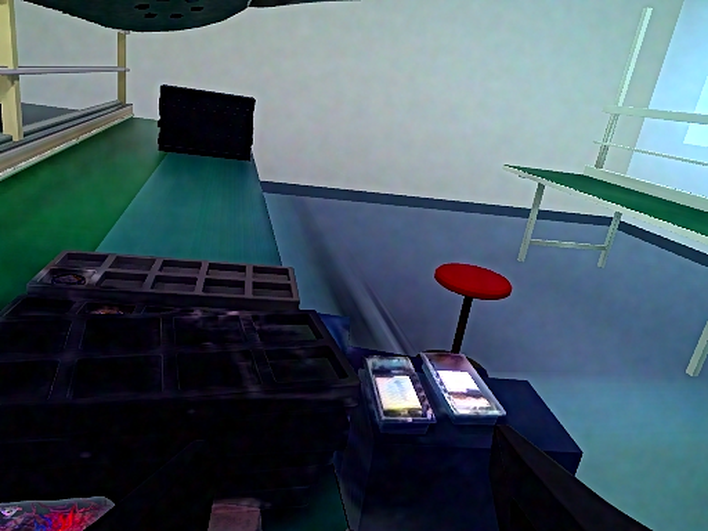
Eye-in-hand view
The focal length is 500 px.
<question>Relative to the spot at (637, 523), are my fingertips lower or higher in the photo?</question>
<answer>Higher.</answer>
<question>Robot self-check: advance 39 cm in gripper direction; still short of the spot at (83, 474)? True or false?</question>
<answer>False.</answer>
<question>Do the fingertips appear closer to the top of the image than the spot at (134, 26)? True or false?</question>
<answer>False.</answer>
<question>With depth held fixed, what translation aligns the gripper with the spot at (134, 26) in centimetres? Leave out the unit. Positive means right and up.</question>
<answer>[-13.0, 9.0]</answer>
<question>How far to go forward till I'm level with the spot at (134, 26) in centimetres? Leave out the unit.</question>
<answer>24.6</answer>
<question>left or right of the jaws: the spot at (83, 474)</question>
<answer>left</answer>
